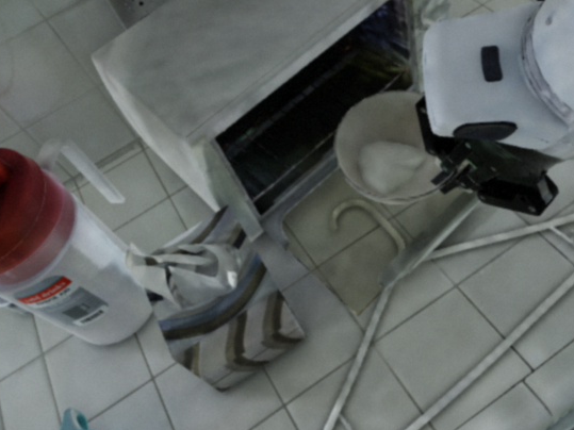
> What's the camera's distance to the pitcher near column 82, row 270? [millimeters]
approximately 513 mm
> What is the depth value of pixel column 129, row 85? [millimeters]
approximately 550 mm
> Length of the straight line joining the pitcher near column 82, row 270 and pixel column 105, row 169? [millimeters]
approximately 311 mm
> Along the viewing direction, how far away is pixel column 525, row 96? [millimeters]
approximately 261 mm
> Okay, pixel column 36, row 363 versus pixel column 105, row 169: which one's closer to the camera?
pixel column 36, row 363
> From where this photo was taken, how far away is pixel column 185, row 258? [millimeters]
approximately 472 mm
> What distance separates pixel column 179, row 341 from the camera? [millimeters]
approximately 461 mm
